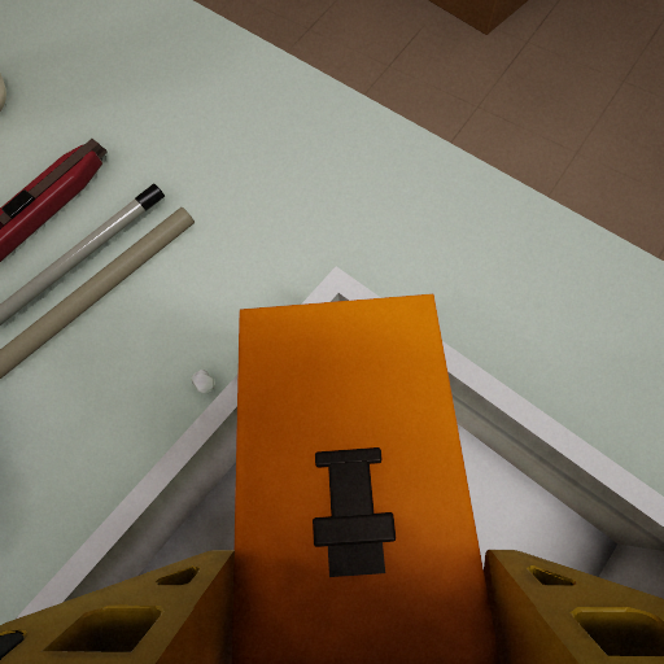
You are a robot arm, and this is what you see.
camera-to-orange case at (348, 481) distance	8.9cm
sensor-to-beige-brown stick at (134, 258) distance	24.6cm
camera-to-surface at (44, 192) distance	26.1cm
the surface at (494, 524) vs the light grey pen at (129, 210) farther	the light grey pen at (129, 210)
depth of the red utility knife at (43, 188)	26.1cm
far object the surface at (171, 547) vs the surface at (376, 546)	the surface at (171, 547)
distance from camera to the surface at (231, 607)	8.4cm
